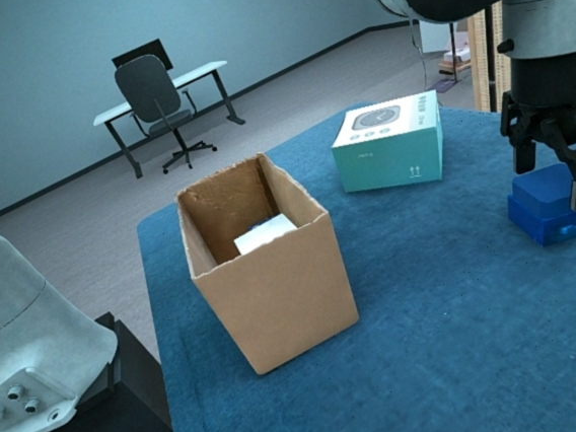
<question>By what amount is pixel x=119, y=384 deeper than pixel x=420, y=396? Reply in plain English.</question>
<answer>Around 0.15 meters, I think.</answer>
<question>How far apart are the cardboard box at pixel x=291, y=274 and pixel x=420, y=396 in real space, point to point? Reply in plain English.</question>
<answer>I get 0.16 meters.</answer>
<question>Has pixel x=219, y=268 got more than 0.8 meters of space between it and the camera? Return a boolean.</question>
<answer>False</answer>
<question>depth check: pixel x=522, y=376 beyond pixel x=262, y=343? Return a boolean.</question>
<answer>False</answer>
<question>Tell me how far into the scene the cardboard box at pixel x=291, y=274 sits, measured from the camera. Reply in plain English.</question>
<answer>0.35 meters, roughly.</answer>
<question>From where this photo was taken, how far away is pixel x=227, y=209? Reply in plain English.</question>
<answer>Somewhere near 0.55 meters.</answer>
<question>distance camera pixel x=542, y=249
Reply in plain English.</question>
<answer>0.41 meters from the camera.</answer>
